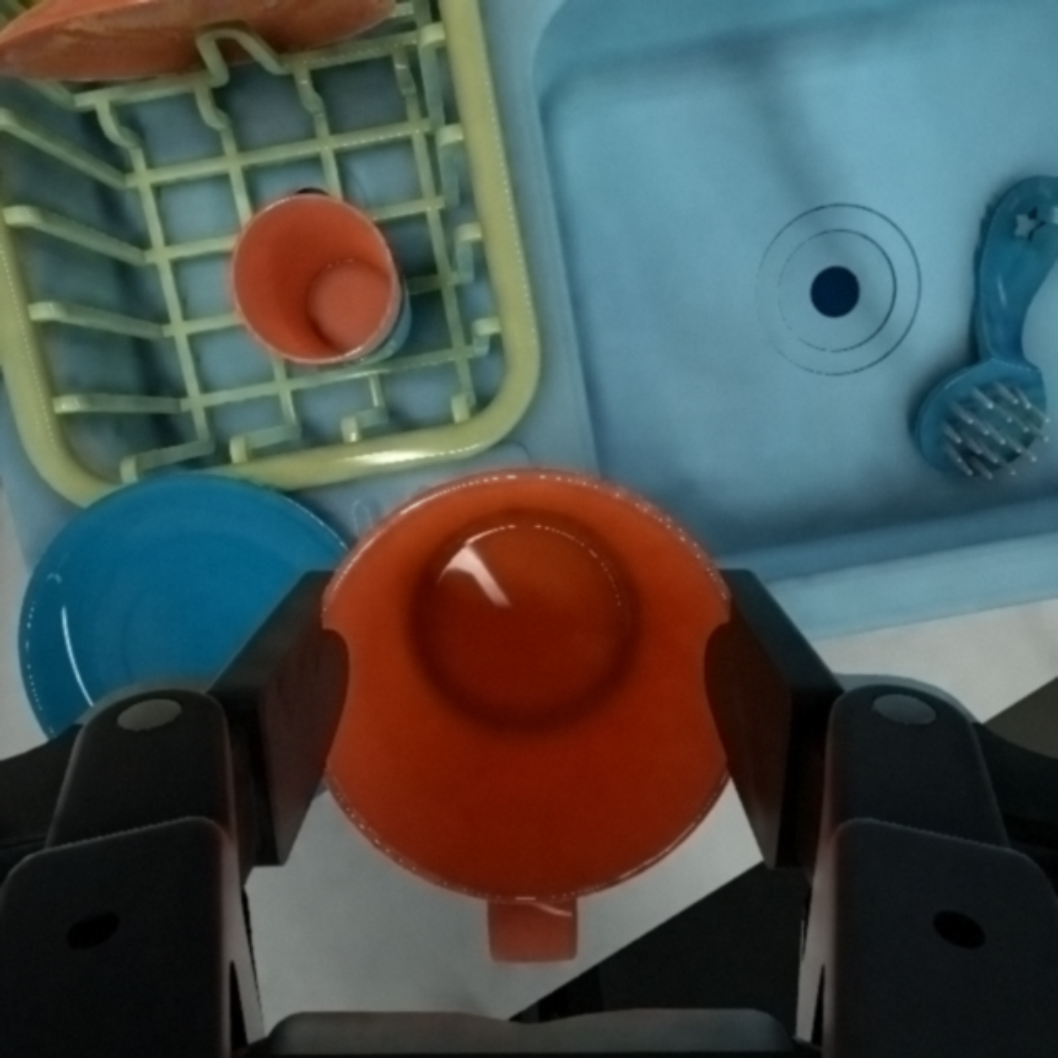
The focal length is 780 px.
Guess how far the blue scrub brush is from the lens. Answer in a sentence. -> The distance from the camera to the blue scrub brush is 265mm.
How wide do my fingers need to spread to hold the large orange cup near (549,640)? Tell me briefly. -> In reality, the large orange cup near (549,640) is 58mm wide.
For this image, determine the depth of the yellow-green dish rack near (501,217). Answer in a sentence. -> Looking through the camera, the yellow-green dish rack near (501,217) is about 202mm away.
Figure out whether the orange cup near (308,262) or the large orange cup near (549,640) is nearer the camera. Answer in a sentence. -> The large orange cup near (549,640) and the orange cup near (308,262) differ in depth, and the closer of them is the large orange cup.
